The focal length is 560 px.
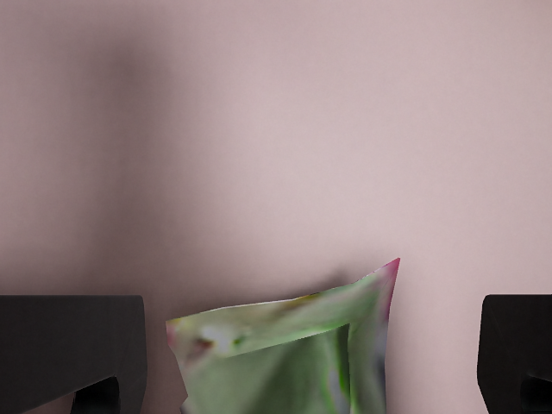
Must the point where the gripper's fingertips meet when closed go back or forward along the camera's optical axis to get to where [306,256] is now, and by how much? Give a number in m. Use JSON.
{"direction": "forward", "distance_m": 0.041}

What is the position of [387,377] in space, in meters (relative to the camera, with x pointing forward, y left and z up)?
(0.125, -0.025, -0.038)

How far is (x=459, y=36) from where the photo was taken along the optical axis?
173 mm

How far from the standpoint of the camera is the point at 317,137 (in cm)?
13.8

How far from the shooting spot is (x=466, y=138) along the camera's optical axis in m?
0.160

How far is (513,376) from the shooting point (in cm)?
7.3

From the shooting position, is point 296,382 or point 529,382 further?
point 296,382

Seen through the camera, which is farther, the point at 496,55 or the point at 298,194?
the point at 496,55

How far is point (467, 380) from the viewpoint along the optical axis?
13.3 cm

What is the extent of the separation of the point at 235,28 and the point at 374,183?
0.052 meters

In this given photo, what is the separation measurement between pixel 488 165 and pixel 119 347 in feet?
0.409

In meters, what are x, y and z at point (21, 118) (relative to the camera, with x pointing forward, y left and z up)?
(0.109, 0.050, 0.017)

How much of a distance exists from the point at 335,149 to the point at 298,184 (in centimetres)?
1.5

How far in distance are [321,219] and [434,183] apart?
1.49 inches

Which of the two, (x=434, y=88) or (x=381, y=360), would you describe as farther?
(x=434, y=88)

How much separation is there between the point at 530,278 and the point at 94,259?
11.5 cm

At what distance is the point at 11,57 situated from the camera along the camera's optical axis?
0.368 feet

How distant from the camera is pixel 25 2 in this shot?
117 mm

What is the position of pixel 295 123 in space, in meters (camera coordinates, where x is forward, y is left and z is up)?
(0.136, -0.005, 0.020)

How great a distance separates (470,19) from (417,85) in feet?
0.129

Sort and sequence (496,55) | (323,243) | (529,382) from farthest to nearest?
1. (496,55)
2. (323,243)
3. (529,382)

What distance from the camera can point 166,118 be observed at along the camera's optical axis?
0.122m

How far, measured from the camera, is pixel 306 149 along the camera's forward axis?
0.135 m

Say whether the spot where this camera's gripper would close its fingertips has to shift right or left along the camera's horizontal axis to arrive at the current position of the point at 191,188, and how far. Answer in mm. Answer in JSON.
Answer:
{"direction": "left", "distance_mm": 24}

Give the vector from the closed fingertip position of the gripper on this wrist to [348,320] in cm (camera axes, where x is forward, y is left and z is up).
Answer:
(1.8, -0.8, -0.1)

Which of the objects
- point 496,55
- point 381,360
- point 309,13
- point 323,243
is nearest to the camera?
point 381,360

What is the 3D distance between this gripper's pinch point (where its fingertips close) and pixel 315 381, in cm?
3.2
